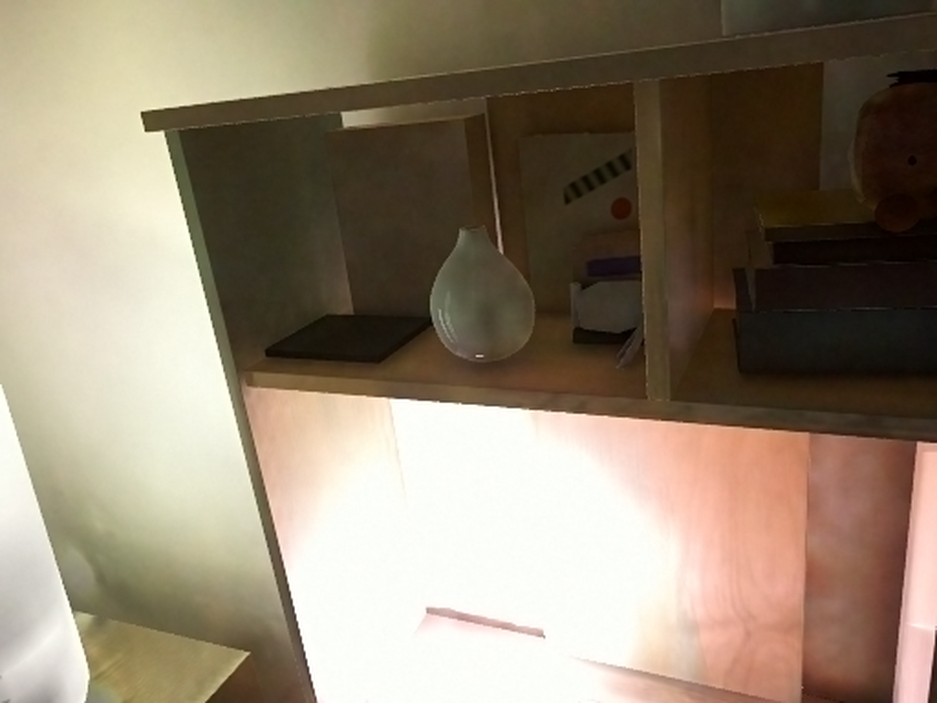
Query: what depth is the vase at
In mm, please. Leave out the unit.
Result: 648
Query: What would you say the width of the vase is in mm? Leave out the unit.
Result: 88
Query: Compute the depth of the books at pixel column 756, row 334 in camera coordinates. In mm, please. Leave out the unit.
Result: 583
